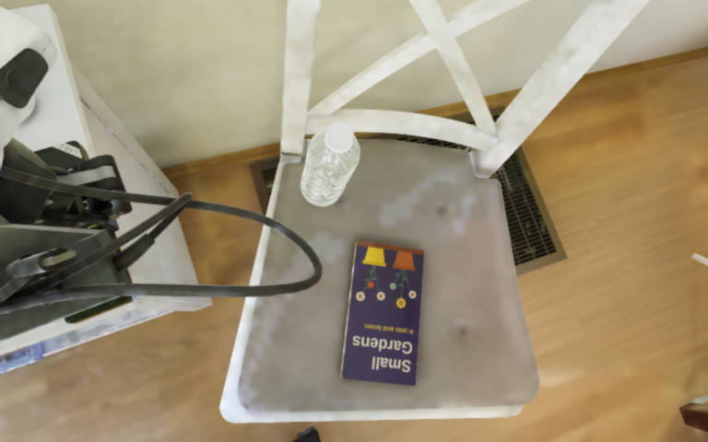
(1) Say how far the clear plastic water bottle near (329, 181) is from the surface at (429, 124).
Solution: 209 mm
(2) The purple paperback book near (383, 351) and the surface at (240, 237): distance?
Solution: 634 mm
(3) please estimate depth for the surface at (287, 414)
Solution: 560 mm
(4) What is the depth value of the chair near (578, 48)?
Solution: 465 mm
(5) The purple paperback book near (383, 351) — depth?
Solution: 556 mm
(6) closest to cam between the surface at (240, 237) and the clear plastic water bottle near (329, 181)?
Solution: The clear plastic water bottle near (329, 181)
